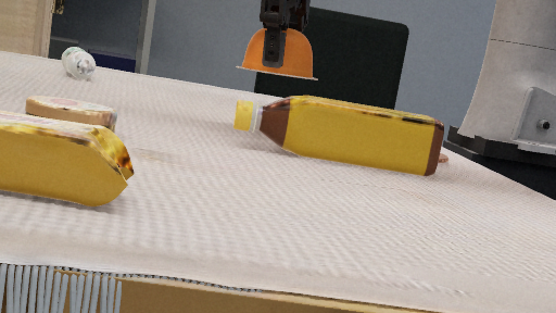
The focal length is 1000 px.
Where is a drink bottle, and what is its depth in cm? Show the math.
Position in the image: (366, 148)
Edges: (252, 117), (440, 148)
Size in pixels = sqrt((440 - 252)^2 + (148 - 117)^2) = 191 px
True size: about 18.9 cm
Depth = focal length * true size / size in pixels = 1000 * 18.9 / 191 = 99.0 cm
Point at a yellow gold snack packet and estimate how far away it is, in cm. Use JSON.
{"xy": [78, 148], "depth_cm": 56.6}
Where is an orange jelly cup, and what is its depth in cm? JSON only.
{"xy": [300, 59], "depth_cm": 108.1}
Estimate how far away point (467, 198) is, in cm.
90.8
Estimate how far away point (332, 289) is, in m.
0.487
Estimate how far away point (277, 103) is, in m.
0.989
